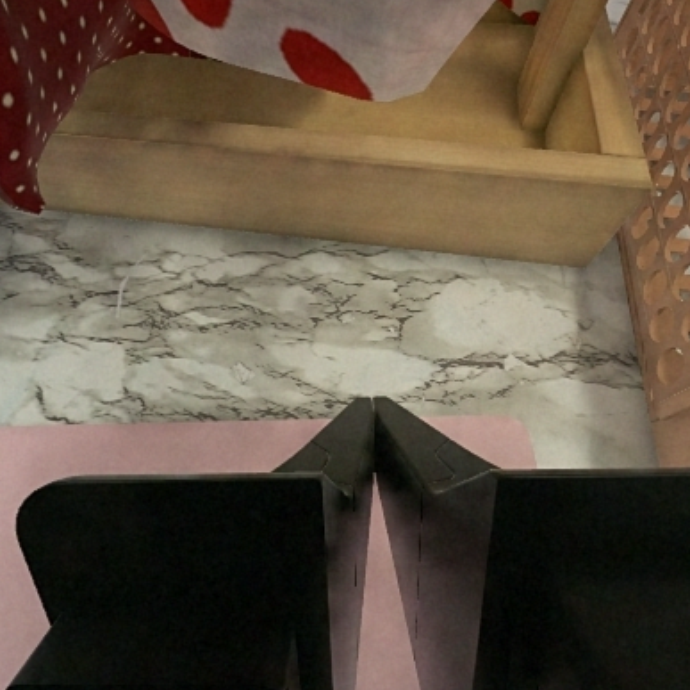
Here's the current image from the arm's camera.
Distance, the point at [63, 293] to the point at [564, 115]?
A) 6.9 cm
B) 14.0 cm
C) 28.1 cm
C
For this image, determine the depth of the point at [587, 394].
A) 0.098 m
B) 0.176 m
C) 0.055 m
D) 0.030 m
B
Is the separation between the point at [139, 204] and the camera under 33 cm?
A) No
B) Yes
B
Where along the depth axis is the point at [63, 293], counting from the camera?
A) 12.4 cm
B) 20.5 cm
B
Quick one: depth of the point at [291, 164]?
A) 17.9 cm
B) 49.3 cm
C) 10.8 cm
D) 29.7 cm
A
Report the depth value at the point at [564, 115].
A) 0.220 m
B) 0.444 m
A
